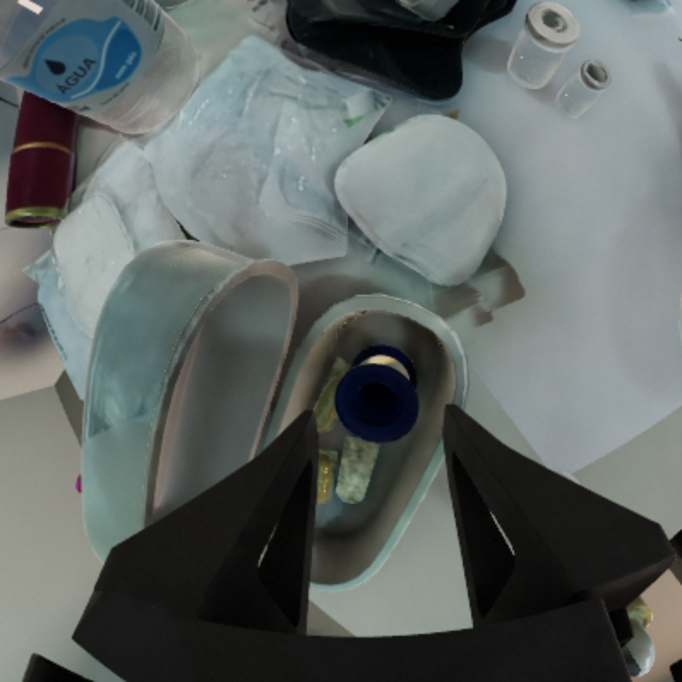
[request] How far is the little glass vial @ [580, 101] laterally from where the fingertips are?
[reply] Right: 0.092 meters.
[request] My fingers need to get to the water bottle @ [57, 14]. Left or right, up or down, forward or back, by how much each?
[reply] Left: 0.114 meters; up: 0.142 meters; forward: 0.022 meters.
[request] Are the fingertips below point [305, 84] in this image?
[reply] Yes.
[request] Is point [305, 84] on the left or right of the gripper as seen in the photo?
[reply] Left.
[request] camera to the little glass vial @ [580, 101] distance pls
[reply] Around 0.140 meters.
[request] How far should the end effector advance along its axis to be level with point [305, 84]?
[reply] Around 0.108 meters.
